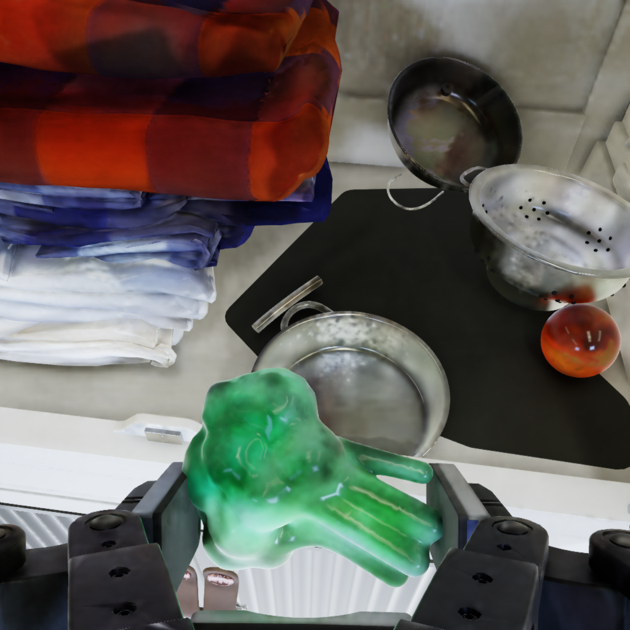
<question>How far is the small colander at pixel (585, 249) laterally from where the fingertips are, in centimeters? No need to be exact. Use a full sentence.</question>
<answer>Measured sideways from the fingers, the position of the small colander is 16 cm right.</answer>
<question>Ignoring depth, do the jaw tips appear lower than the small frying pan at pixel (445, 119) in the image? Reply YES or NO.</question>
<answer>YES.</answer>
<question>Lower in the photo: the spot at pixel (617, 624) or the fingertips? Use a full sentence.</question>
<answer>The spot at pixel (617, 624) is lower in the photo.</answer>
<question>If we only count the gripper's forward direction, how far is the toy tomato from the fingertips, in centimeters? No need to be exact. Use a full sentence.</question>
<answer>Ignoring sideways offset, the toy tomato is ahead of the fingertips along the gripper's pointing direction by 14 cm.</answer>
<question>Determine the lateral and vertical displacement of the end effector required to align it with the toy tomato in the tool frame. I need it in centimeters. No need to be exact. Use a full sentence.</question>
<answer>In its own frame, the gripper should go toward the toy tomato by 13 cm right and 3 cm up.</answer>
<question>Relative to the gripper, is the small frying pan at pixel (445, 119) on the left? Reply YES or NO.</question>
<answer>NO</answer>
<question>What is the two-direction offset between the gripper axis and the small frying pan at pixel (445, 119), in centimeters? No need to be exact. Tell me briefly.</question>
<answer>Shift 9 cm right and 16 cm up.</answer>
